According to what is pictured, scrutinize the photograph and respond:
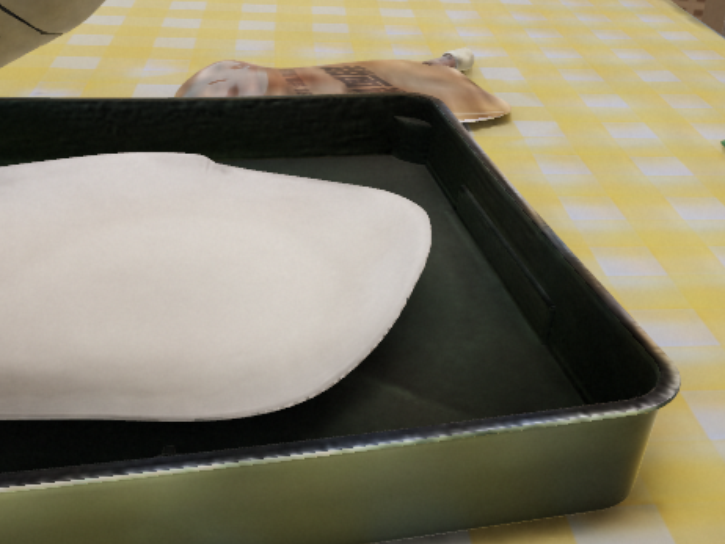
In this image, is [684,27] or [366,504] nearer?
[366,504]

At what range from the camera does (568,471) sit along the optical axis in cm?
26.5

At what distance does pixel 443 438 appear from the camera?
245mm

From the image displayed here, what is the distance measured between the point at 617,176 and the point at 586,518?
263 millimetres

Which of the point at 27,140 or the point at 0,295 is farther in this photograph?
the point at 27,140

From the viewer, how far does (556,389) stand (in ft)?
1.054

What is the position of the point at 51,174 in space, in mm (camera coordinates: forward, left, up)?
(423, 132, 42)

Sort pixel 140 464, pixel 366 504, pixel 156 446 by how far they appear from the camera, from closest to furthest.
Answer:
pixel 140 464 < pixel 366 504 < pixel 156 446

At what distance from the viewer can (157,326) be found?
342 mm

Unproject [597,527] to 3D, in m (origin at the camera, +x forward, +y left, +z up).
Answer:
(0.270, -0.065, -0.071)

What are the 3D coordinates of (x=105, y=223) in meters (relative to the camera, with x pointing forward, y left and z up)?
(0.410, 0.106, 0.020)

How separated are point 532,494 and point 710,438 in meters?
0.076

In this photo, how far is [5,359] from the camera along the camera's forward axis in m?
0.320

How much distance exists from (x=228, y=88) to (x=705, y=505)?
367mm

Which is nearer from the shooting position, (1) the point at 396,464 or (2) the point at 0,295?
(1) the point at 396,464

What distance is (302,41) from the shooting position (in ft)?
2.295

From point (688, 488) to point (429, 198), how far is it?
0.207 metres

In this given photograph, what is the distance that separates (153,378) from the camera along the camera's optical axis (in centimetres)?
31.4

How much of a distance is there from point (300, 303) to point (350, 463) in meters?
0.120

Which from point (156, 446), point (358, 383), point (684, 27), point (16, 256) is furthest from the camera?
point (684, 27)

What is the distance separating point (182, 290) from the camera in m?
0.364

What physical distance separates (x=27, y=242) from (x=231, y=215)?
8.2cm

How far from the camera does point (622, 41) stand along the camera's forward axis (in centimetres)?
73.8
